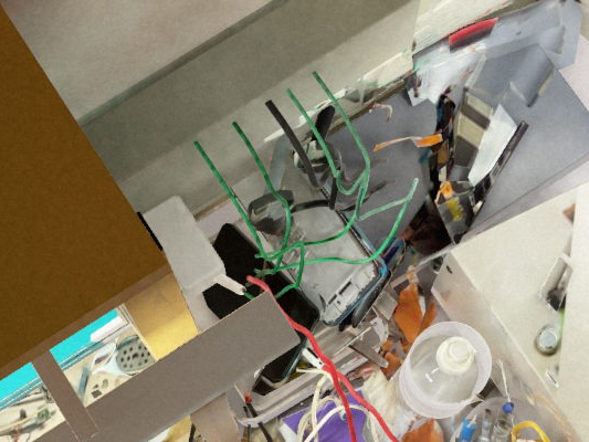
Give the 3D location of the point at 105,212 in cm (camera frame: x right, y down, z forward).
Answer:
(-7.5, -0.3, 57.5)

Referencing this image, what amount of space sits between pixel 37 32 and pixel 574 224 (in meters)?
0.511

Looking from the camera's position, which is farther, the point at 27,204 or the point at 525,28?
the point at 525,28

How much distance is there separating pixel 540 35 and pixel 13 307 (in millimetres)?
850

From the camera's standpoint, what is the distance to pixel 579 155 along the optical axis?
129.3cm

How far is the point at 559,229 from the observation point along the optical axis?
1144mm

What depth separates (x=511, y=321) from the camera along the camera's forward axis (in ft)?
3.701

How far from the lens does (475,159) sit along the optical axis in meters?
1.280

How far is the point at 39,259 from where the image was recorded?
57.1cm

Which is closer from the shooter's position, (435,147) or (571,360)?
(571,360)

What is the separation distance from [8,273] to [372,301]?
2.163 ft

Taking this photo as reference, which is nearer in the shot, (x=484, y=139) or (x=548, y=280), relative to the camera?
(x=548, y=280)

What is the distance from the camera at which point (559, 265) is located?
113.5 cm

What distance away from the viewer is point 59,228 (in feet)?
1.883

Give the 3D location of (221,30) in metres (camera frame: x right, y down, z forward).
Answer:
(-0.049, -0.128, 0.966)

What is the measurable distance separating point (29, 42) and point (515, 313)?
0.485m

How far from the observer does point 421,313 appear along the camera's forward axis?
1.283m
